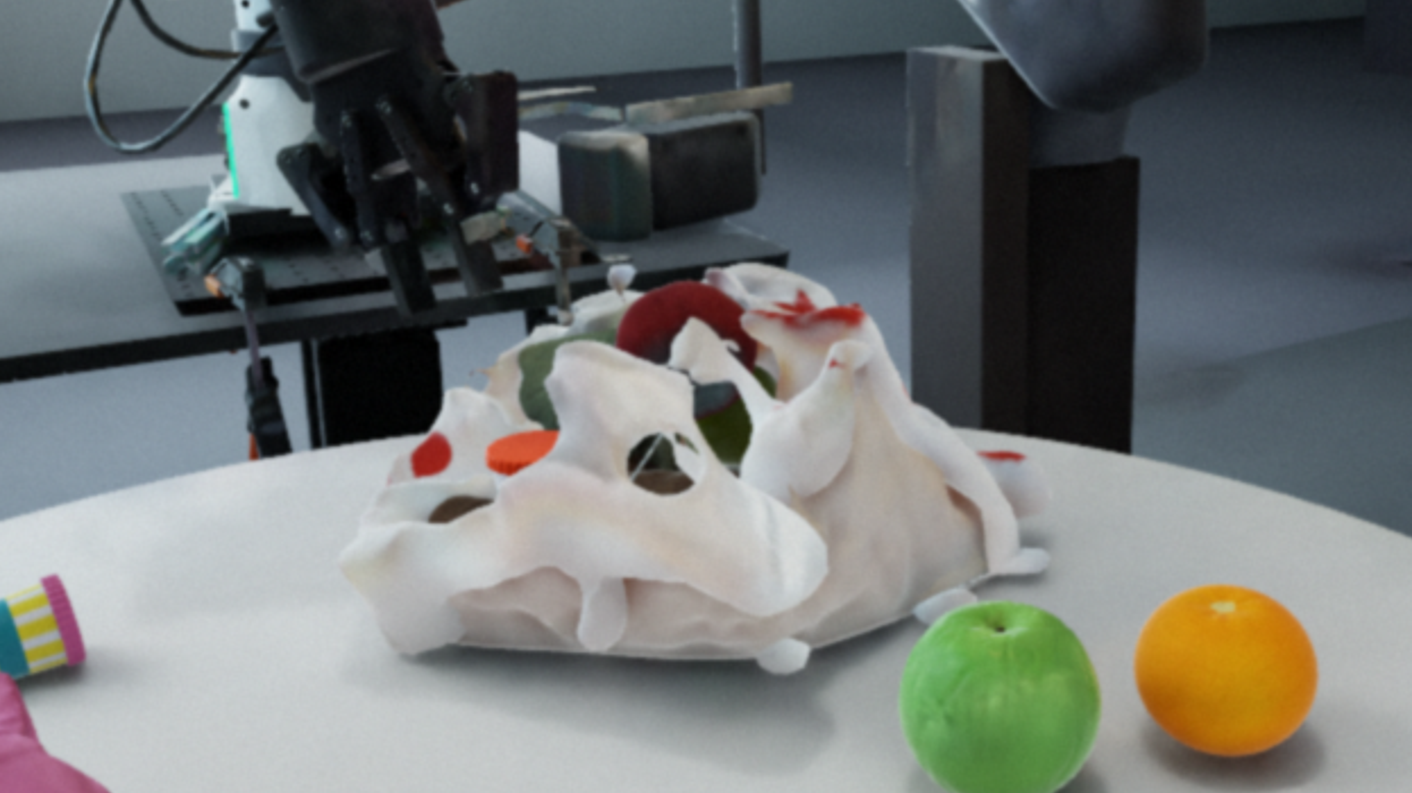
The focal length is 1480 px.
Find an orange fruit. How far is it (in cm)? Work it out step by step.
Location: (1259, 653)
Opposite edges: (1133, 670), (1318, 670)
Apparent span = 1318 - 1133 = 185 px
Physical span ≈ 7.2 cm
Distance = focal length × physical span / apparent span = 1480 × 7.2 / 185 = 57.6 cm
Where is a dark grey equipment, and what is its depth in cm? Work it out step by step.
Location: (703, 150)
Opposite edges: (669, 100), (686, 224)
Apparent span = √((686 - 669)² + (224 - 100)²) = 125 px
Physical span ≈ 11.0 cm
Distance = focal length × physical span / apparent span = 1480 × 11.0 / 125 = 130.2 cm
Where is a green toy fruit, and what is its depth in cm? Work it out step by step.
Location: (1009, 730)
Opposite edges: (927, 630), (1073, 776)
Apparent span = √((1073 - 927)² + (776 - 630)²) = 206 px
Physical span ≈ 7.6 cm
Distance = focal length × physical span / apparent span = 1480 × 7.6 / 206 = 54.6 cm
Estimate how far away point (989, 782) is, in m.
0.54
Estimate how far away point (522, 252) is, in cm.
114.9
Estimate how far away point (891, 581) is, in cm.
69.9
